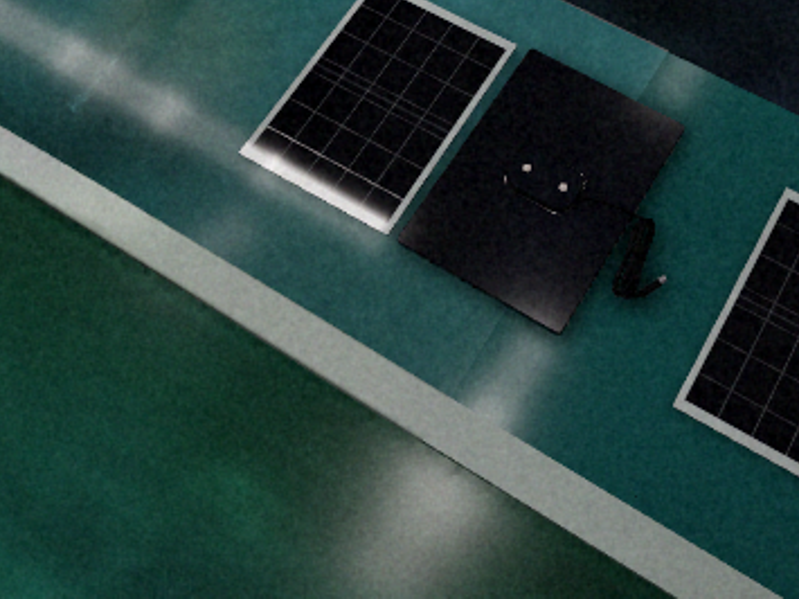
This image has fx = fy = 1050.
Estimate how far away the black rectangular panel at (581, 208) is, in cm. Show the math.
Real span ≈ 17.8 cm
Edges: (465, 141), (650, 248)
Apparent span = √((650 - 465)² + (248 - 141)²) = 214 px
Depth = focal length × real span / apparent span = 1050 × 17.8 / 214 = 87.3 cm
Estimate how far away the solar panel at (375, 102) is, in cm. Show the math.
Real span ≈ 20.7 cm
Edges: (312, 195), (441, 7)
Apparent span = √((441 - 312)² + (195 - 7)²) = 228 px
Depth = focal length × real span / apparent span = 1050 × 20.7 / 228 = 95.3 cm
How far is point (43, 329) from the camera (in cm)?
82.4
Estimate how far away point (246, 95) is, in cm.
90.4
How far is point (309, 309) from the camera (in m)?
0.821
